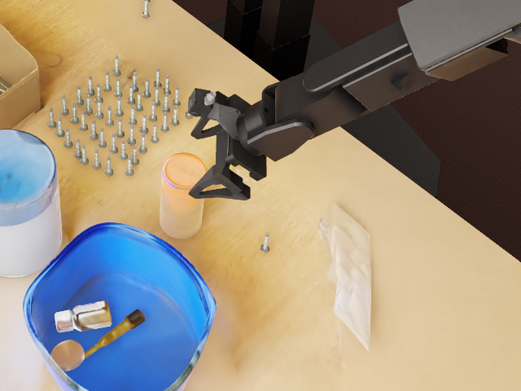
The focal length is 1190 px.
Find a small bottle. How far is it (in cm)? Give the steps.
Pixel: (97, 314)
Edge pixels: (72, 319), (110, 312)
Apparent size = √((110 − 72)² + (319 − 312)²) = 39 px
Real size ≈ 4.9 cm
Depth = focal length × real size / apparent size = 1190 × 4.9 / 39 = 149.5 cm
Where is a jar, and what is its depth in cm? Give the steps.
Pixel: (177, 217)
Edge pixels: (160, 210), (202, 214)
Apparent size = √((202 − 160)² + (214 − 210)²) = 42 px
Real size ≈ 5.8 cm
Depth = focal length × real size / apparent size = 1190 × 5.8 / 42 = 164.3 cm
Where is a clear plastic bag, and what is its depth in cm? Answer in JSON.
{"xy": [358, 296], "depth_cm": 158.4}
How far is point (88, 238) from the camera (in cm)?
153.4
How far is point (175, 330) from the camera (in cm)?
157.3
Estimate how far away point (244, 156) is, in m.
1.503
